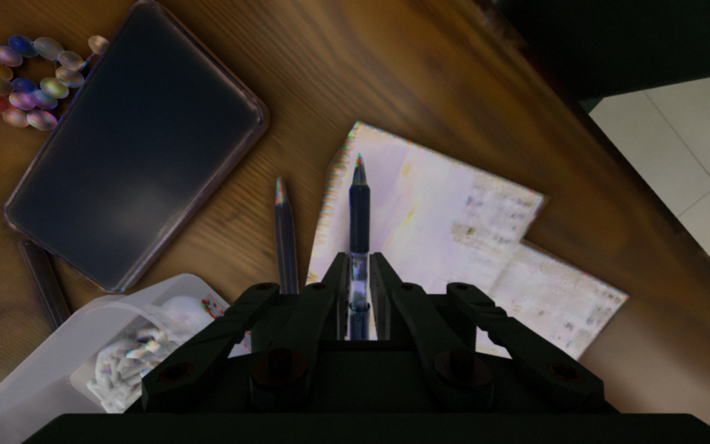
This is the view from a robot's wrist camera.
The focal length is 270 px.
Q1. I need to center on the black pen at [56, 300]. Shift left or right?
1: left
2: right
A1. 1

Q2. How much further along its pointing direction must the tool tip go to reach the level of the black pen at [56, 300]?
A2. 11mm

